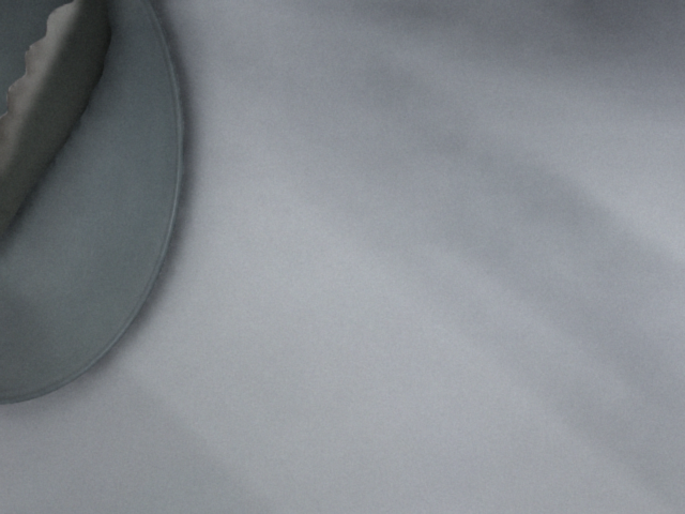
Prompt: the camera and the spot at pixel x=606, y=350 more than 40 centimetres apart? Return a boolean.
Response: False

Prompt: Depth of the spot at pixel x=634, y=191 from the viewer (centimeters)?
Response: 22.6 centimetres

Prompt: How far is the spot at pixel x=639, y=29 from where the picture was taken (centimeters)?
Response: 22.2 centimetres

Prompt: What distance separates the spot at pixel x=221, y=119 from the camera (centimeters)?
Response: 27.5 centimetres

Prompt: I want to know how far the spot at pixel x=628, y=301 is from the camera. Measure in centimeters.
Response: 22.9 centimetres

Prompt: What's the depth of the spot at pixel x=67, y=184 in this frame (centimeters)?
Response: 29.6 centimetres

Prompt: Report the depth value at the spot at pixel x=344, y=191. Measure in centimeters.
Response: 26.0 centimetres

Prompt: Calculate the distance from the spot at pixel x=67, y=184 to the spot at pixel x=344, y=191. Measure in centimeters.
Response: 11.4 centimetres

